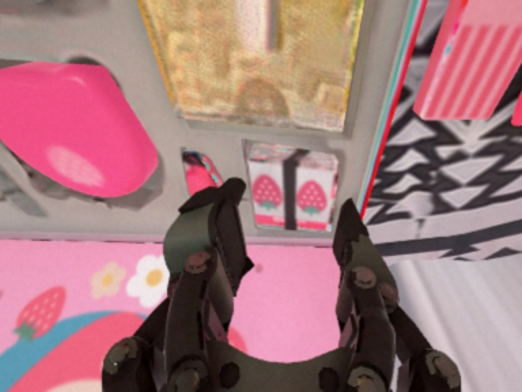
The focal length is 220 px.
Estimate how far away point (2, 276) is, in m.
0.159
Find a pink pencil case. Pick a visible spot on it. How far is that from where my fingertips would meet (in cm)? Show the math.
Where the fingertips would meet: at (292, 206), depth ~ 13.2 cm
Pink pencil case: at (462, 89), depth ~ 13.2 cm
Forward = object depth - fingertip depth = 13.2 - 13.2 = 0.0 cm
Right of the fingertips ~ 10.0 cm
Down from the fingertips ~ -6.9 cm
Straight-line distance = sqrt(forward**2 + right**2 + down**2) = sqrt(0.0**2 + 10.0**2 + (-6.9)**2) = 12.1 cm
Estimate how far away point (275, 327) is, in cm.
13.9
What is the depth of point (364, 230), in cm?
10.6
